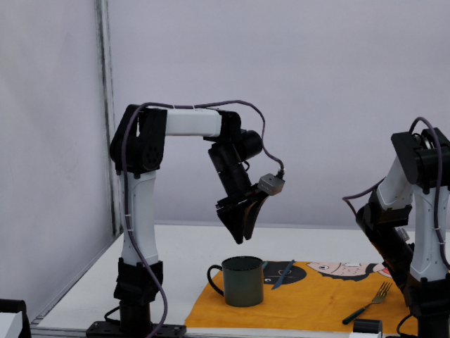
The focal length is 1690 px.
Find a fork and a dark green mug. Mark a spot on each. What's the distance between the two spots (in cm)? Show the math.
Fork: at (376, 298), depth ≈ 361.3 cm
Dark green mug: at (251, 290), depth ≈ 360.4 cm
Offset in the image plane ≈ 26.9 cm
Depth offset = 361.3 − 360.4 = 0.9 cm
Straight-line distance = √(offset in the image plane² + depth offset²) = √(26.9² + 0.9²) = 26.9 cm
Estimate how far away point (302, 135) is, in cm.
409.9
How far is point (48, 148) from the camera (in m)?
3.837
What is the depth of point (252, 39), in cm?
406.4
